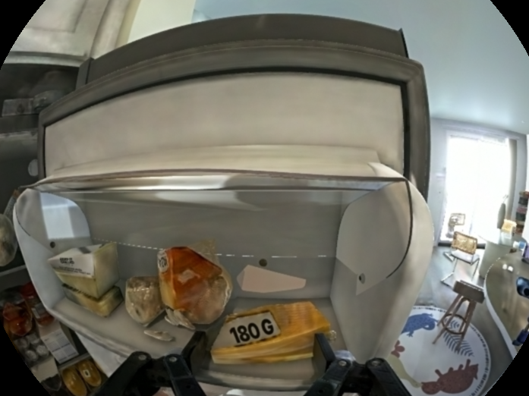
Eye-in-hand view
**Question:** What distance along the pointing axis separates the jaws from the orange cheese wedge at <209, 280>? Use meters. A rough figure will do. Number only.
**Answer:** 0.02

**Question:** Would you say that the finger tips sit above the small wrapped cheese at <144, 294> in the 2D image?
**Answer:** No.

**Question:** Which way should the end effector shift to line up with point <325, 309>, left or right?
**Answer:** right

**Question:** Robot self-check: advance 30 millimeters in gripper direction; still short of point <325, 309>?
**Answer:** Yes.

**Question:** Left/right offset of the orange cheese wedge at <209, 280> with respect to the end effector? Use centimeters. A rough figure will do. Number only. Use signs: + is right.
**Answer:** -4

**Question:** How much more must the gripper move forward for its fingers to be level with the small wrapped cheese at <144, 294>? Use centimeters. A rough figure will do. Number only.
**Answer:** 2

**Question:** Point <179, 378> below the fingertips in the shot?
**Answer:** Yes.

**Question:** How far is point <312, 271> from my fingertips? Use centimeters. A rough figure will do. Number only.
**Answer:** 9

